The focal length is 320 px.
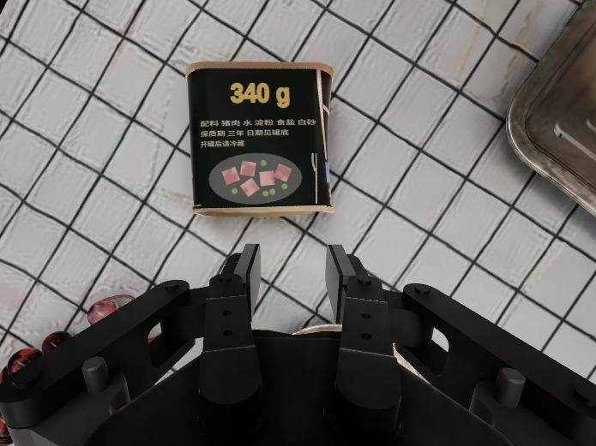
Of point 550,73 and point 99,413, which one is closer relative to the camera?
point 99,413

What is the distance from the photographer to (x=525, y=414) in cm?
7.3

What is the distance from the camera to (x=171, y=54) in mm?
234

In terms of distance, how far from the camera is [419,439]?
0.191ft

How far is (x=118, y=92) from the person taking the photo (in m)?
0.232

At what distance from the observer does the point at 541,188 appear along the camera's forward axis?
0.801 ft

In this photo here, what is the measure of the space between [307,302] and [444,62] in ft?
0.647

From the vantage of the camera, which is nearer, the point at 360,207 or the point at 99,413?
the point at 99,413

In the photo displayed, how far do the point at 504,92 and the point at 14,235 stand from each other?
14.61 inches

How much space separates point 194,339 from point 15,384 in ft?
0.187

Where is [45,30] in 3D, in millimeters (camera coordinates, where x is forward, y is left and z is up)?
(232, 187, 141)

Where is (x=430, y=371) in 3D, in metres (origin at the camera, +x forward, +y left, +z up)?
(0.101, -0.041, -0.048)

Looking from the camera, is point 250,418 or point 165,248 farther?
point 165,248

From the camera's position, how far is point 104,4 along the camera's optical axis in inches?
9.19

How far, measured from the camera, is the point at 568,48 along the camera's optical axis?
0.232 m

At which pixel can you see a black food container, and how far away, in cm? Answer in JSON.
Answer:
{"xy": [243, 134], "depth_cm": 19.0}

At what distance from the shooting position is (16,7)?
9.11 inches

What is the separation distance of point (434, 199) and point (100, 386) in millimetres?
228
